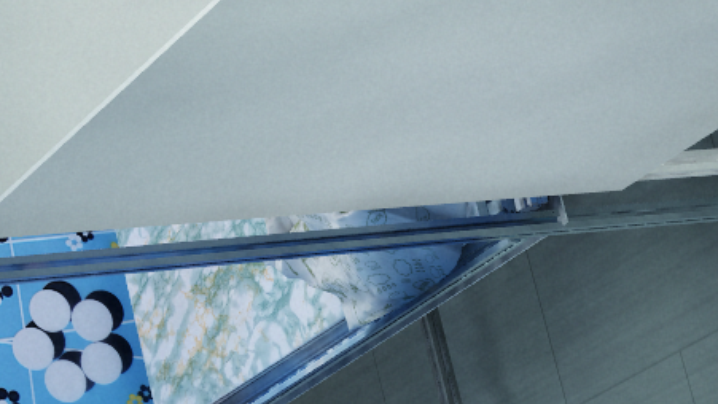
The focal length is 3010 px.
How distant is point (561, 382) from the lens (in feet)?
18.079

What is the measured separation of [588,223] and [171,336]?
1089mm

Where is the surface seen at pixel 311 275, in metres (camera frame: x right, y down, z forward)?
(-0.073, 0.113, 4.590)

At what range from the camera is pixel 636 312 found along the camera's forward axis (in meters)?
5.302

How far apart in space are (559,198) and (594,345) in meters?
1.150

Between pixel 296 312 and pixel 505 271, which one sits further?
pixel 505 271

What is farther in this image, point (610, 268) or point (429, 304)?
point (610, 268)

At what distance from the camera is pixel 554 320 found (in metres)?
5.515

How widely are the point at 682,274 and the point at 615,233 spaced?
199 mm

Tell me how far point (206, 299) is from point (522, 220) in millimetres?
929

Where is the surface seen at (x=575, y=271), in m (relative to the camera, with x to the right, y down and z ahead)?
(0.392, 0.125, 5.450)

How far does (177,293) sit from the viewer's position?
514.3 cm

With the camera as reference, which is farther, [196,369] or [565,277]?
[565,277]

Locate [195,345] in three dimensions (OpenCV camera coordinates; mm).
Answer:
(-279, 245, 5101)

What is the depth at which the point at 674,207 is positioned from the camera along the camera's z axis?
4421 mm

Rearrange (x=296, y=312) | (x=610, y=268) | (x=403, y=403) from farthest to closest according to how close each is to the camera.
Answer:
1. (x=403, y=403)
2. (x=610, y=268)
3. (x=296, y=312)

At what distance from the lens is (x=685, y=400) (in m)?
5.198

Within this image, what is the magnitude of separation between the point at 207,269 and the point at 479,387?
2.889ft

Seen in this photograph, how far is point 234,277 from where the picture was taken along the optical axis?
4.967 meters

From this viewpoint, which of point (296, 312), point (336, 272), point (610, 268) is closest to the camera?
point (336, 272)

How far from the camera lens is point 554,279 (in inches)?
216.79

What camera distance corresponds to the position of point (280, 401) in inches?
197.80

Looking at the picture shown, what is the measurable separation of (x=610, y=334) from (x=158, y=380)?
815 mm
